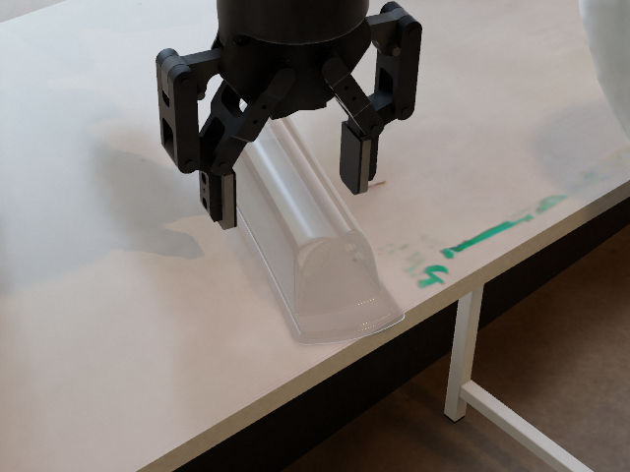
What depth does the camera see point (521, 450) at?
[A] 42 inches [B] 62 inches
B

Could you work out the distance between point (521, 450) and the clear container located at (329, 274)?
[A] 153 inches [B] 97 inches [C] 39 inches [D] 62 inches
C

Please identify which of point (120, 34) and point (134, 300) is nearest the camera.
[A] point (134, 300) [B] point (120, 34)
A

